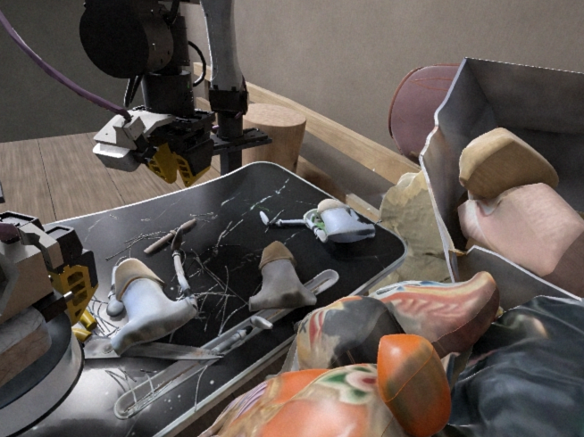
Operator: So how far is the spot at pixel (104, 16) from the tan block seen at (504, 151)?
Robot: 14.9 inches
Operator: So how far is the spot at pixel (392, 364) from the long slotted strip seen at (118, 412)?
Robot: 10.1 inches
Operator: So how far is the spot at pixel (407, 365) from the spot at pixel (116, 160)?
Robot: 12.4 inches
Operator: So how far is the spot at pixel (126, 425) from the spot at pixel (82, 341)?
Robot: 3.9 inches
